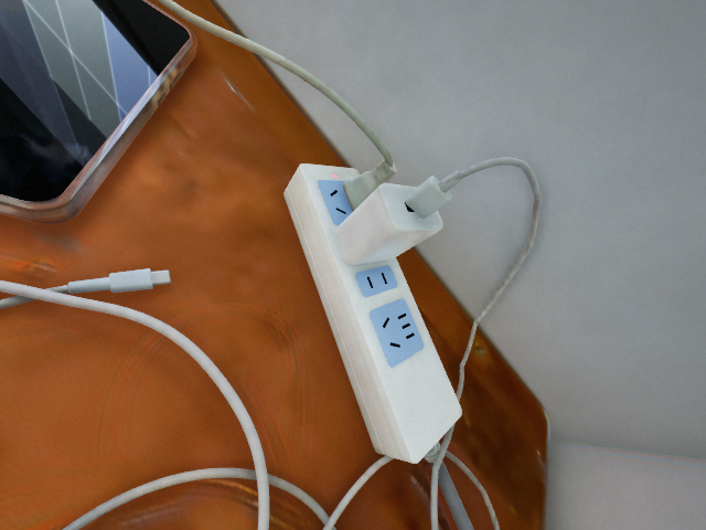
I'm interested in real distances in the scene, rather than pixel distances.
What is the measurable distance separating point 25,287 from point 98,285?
19 mm

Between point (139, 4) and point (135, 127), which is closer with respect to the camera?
point (135, 127)

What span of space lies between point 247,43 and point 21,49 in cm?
10.2

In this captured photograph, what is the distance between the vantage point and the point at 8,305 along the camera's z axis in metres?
0.095

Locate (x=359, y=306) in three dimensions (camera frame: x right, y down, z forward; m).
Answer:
(0.003, 0.024, 0.145)

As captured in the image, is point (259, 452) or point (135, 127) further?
point (135, 127)

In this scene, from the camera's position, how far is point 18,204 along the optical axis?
9.8cm

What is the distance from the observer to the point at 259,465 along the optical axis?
0.100m

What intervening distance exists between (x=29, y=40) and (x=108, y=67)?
1.09 inches

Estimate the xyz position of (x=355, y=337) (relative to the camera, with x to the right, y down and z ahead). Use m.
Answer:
(0.002, 0.041, 0.146)

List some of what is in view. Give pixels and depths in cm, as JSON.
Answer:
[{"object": "white charging cable", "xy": [224, 389], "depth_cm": 10.5}, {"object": "usb plug", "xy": [430, 195], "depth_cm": 11.8}, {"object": "white power strip", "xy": [404, 378], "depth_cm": 14.3}, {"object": "white charger", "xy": [359, 233], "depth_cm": 13.6}, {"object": "charging cable plug", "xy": [161, 277], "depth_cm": 12.3}]

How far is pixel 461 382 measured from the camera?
18.8 centimetres

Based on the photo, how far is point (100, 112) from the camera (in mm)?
128

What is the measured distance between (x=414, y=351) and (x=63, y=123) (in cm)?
21.0

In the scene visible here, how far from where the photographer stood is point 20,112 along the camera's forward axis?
4.33 inches

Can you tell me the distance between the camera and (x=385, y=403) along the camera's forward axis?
135 mm

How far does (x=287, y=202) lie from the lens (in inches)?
7.16
